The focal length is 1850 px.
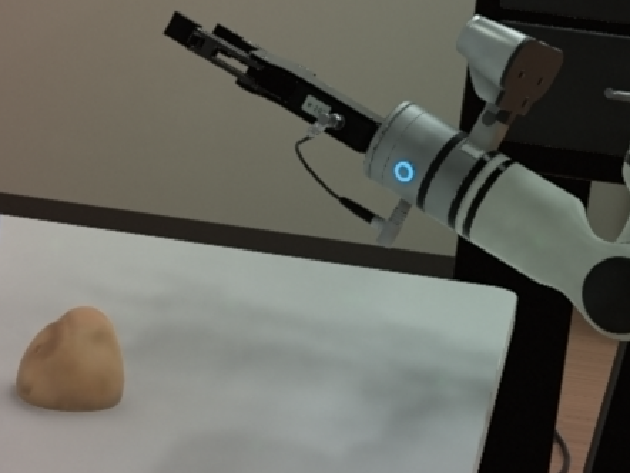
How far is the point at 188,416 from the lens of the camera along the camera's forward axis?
1.000 meters

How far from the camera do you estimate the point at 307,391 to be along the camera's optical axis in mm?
1078

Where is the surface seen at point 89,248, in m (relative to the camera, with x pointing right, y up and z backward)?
(-0.170, -0.009, -1.401)

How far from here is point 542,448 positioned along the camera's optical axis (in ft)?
6.259

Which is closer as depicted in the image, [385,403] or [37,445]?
[37,445]

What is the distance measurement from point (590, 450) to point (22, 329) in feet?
3.149

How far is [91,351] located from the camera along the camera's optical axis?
39.06 inches

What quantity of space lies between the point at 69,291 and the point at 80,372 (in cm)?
27.6

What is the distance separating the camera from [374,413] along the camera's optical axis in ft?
3.434

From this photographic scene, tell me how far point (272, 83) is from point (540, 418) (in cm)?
81.2

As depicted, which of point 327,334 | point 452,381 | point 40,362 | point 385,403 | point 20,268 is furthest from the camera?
point 20,268

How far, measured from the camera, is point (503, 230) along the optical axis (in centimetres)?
112.7

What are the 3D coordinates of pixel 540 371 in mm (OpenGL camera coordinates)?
(232, -139, -1894)

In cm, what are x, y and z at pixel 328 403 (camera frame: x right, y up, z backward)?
(0.8, -9.6, -105.6)

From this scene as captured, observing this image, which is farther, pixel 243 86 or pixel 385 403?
pixel 243 86

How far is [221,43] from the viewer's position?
117.1cm

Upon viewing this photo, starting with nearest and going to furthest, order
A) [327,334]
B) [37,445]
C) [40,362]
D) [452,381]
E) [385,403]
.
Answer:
[37,445] → [40,362] → [385,403] → [452,381] → [327,334]

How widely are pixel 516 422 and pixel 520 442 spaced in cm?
2.2

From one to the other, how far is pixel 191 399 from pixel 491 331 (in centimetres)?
31.7

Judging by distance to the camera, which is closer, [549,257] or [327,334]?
[549,257]

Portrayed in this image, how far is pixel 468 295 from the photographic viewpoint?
1.393m

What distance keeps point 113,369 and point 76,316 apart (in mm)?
35

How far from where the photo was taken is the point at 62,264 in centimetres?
133.7
